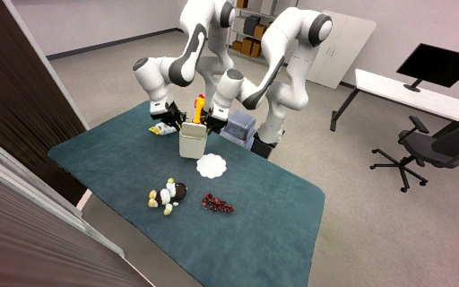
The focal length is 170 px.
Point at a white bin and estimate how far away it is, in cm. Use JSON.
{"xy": [195, 139], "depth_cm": 81.7}
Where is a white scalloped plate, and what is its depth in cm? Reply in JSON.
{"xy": [208, 161], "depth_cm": 97.1}
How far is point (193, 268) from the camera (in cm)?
64.1
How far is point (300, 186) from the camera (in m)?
0.96
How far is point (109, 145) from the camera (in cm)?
97.6
